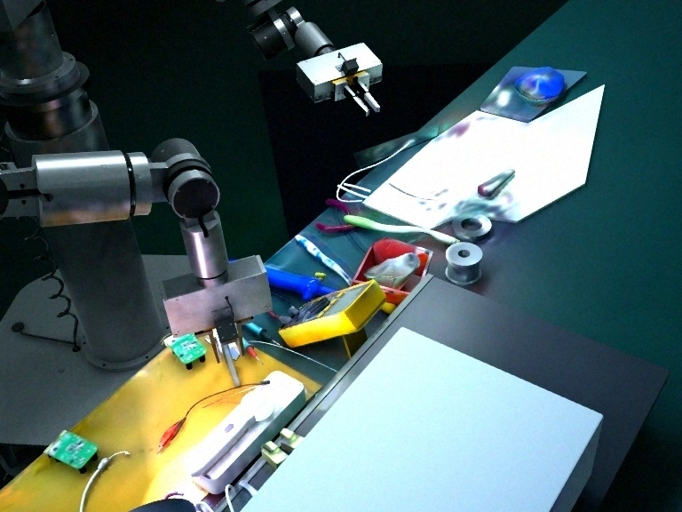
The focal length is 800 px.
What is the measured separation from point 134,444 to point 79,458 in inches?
2.96

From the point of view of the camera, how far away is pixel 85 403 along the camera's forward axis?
1.624 meters

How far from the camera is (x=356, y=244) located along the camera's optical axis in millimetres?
1429

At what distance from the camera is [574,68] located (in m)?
1.870

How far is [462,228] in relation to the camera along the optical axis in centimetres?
142.6

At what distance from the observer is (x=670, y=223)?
1.415m

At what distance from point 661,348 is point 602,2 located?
4.130ft

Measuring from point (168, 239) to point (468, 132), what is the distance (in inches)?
50.16

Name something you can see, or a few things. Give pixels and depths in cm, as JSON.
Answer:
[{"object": "grey rectangular plate", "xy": [514, 104], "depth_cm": 174.6}, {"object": "white elongated box", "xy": [293, 390], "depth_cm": 113.3}, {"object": "yellow multimeter", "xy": [337, 308], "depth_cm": 115.2}]

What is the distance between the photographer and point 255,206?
2728mm

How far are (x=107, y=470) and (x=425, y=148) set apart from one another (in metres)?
0.896

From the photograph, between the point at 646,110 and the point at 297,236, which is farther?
the point at 646,110

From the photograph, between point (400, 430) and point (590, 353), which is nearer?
point (400, 430)

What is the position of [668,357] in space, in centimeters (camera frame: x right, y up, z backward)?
(48.1, -14.9, -118.1)

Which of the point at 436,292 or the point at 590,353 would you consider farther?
the point at 436,292

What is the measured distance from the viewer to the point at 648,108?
1713 mm

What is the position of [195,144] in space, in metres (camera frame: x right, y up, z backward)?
(-0.553, 0.424, -3.062)

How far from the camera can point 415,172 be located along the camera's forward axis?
1579 mm
